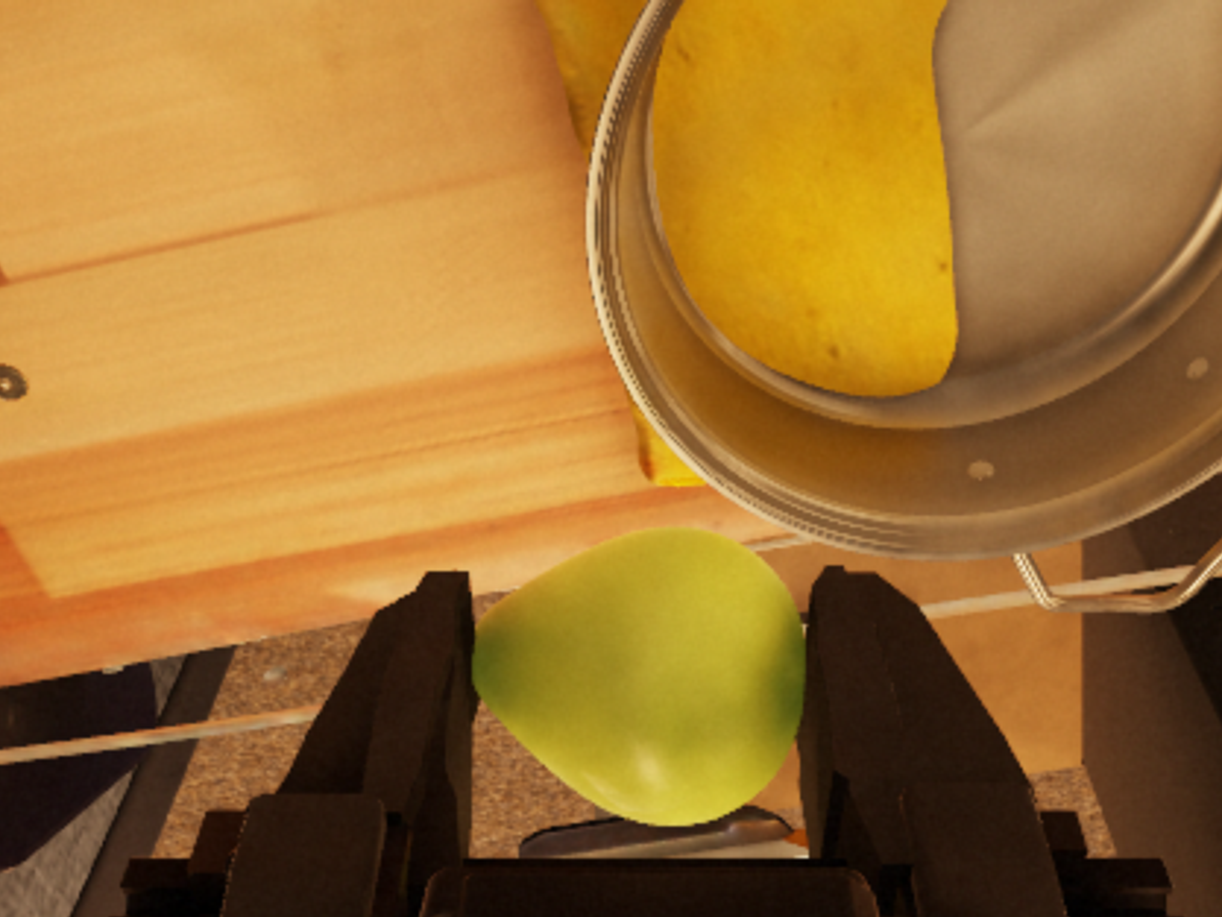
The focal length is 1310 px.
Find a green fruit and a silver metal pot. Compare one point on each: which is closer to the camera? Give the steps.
Green fruit: pixel (660, 713), depth: about 13.6 cm
Silver metal pot: pixel (1217, 288), depth: about 18.7 cm
Depths: 13.6 < 18.7
Answer: green fruit
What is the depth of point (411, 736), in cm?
12.7
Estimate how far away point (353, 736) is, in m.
0.130
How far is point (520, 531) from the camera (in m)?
0.232
